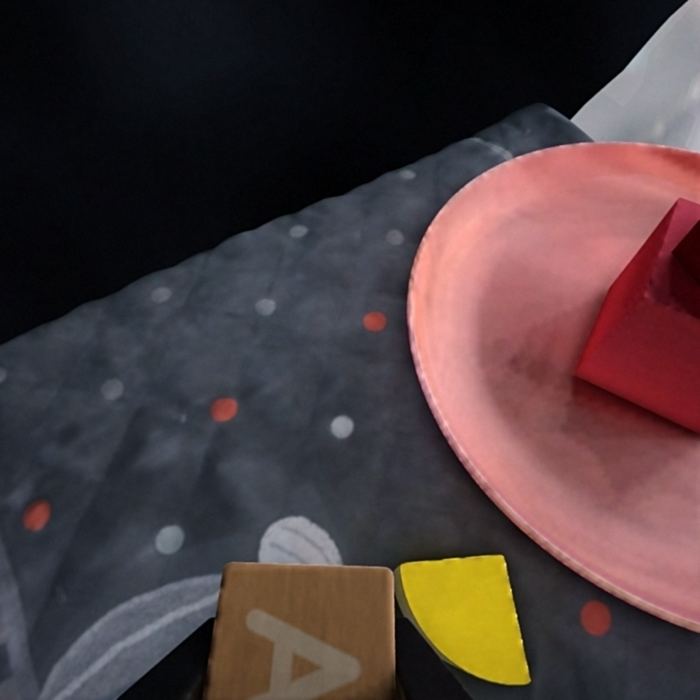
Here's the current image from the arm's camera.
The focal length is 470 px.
Question: Along the gripper's pointing direction, how far is the fingertip plane from the yellow quarter round block at pixel column 485, row 636? I need it in mm.
Answer: Roughly 25 mm ahead of the tips.

Question: Estimate the left/right move needed to align the gripper with the yellow quarter round block at pixel column 485, row 636. I need it in mm.
Answer: Approximately 43 mm right.

